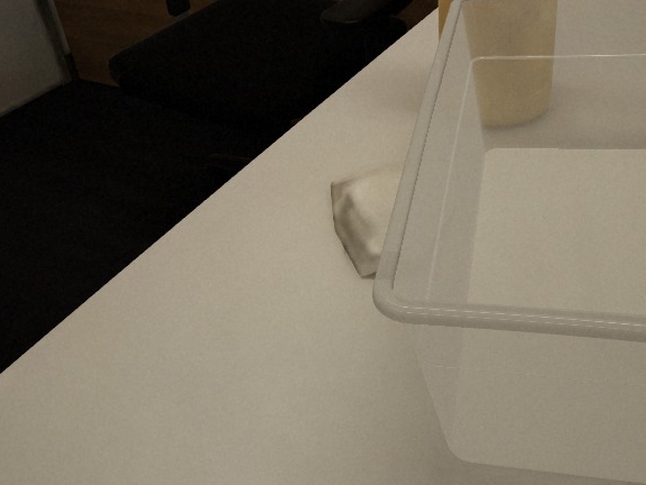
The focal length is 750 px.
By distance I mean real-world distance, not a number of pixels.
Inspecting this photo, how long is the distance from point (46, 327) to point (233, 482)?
54.94 inches

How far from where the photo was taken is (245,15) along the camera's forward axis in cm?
159.0

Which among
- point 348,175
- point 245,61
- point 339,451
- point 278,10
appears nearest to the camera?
point 339,451

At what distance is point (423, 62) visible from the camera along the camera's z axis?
2.381 ft

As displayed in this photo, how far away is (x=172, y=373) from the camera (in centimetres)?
42.5

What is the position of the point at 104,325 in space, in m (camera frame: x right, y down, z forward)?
(-0.136, 0.051, 0.466)

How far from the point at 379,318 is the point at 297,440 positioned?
97 mm

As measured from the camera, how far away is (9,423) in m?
0.408

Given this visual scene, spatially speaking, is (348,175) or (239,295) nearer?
(239,295)

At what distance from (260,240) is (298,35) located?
1036 millimetres

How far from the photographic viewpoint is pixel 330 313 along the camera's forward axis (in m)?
0.451

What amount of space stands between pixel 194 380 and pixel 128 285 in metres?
0.106

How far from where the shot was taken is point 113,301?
483mm

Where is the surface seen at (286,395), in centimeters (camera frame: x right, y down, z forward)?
(-2.0, 8.2, 40.3)

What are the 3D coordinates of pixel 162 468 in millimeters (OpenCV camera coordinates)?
(-80, 113, 373)

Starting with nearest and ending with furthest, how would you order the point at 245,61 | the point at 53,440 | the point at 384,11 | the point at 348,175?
the point at 53,440, the point at 348,175, the point at 384,11, the point at 245,61

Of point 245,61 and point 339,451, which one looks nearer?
point 339,451

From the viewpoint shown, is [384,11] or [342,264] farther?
[384,11]

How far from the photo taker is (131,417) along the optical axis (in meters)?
0.402

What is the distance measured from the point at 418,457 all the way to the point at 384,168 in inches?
10.24

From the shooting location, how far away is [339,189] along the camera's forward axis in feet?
1.793

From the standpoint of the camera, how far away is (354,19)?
1.218 m
